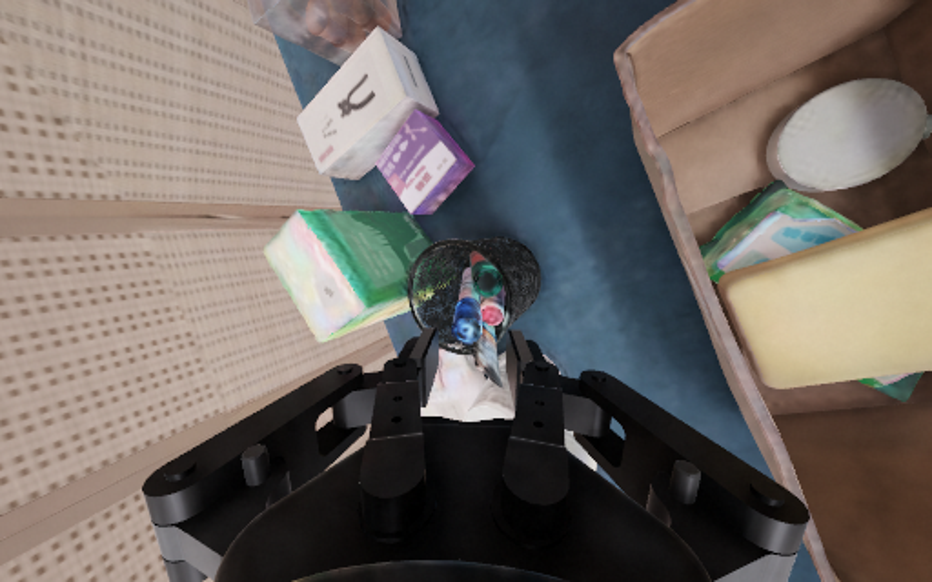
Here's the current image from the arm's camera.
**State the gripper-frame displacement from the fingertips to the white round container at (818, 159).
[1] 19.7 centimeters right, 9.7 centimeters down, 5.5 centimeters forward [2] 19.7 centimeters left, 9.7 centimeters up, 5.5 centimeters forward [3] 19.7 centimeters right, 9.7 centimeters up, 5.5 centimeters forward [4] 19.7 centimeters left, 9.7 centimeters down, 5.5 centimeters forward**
[3] 19.7 centimeters right, 9.7 centimeters up, 5.5 centimeters forward

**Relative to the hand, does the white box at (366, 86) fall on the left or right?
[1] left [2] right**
[1] left

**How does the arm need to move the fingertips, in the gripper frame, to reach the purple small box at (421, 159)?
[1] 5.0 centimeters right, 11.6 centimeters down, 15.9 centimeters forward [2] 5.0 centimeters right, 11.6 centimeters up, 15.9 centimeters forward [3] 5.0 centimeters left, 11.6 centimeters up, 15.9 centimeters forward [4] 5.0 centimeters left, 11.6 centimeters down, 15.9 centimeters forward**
[3] 5.0 centimeters left, 11.6 centimeters up, 15.9 centimeters forward

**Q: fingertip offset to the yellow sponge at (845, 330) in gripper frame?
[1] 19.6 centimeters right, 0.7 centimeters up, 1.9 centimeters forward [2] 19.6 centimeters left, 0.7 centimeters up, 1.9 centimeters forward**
[1] 19.6 centimeters right, 0.7 centimeters up, 1.9 centimeters forward

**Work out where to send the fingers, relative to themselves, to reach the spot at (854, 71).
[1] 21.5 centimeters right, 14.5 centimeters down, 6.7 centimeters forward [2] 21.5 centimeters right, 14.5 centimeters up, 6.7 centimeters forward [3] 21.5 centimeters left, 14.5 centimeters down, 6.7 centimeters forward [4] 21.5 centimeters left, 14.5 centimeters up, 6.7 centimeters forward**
[2] 21.5 centimeters right, 14.5 centimeters up, 6.7 centimeters forward

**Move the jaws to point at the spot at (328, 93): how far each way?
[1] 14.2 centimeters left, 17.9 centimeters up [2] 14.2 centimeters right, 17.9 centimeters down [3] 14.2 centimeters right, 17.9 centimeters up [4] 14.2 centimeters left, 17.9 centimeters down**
[1] 14.2 centimeters left, 17.9 centimeters up

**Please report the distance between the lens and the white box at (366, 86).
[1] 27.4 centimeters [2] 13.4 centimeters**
[1] 27.4 centimeters

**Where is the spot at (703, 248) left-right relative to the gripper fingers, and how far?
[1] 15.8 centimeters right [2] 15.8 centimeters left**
[1] 15.8 centimeters right

